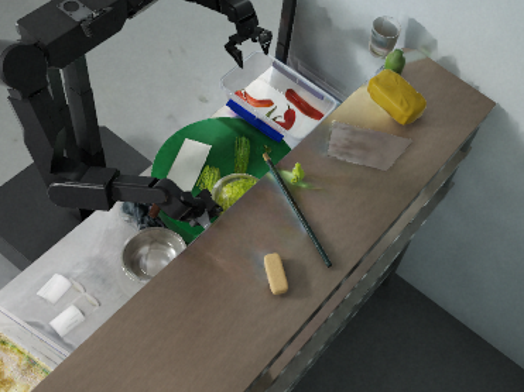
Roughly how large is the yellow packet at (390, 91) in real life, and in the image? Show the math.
Actual size ≈ 17.2 cm
Edges: (373, 76), (418, 116)
Size in the image = √((418 − 373)² + (116 − 76)²) = 60 px
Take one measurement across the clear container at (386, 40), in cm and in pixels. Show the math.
Actual size ≈ 12.7 cm
Edges: (379, 59), (389, 17)
Size in the image = √((389 − 379)² + (59 − 17)²) = 43 px
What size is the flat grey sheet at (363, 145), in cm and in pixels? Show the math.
Actual size ≈ 19.6 cm
Edges: (330, 137), (399, 155)
Size in the image = √((399 − 330)² + (155 − 137)²) = 71 px
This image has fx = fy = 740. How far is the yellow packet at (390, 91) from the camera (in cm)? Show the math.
Depth = focal length × actual size / size in the image = 740 × 17.2 / 60 = 212.1 cm
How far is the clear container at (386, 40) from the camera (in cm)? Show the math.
Depth = focal length × actual size / size in the image = 740 × 12.7 / 43 = 218.6 cm
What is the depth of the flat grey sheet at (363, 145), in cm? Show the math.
Depth = focal length × actual size / size in the image = 740 × 19.6 / 71 = 204.3 cm
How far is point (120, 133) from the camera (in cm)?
336.0
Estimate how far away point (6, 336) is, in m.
1.981
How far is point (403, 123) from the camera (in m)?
2.084
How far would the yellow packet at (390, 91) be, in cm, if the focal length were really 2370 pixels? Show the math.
Depth = focal length × actual size / size in the image = 2370 × 17.2 / 60 = 679.4 cm
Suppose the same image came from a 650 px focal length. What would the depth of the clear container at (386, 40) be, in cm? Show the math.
Depth = focal length × actual size / size in the image = 650 × 12.7 / 43 = 192.0 cm
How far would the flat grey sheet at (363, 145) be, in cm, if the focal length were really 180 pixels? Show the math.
Depth = focal length × actual size / size in the image = 180 × 19.6 / 71 = 49.7 cm
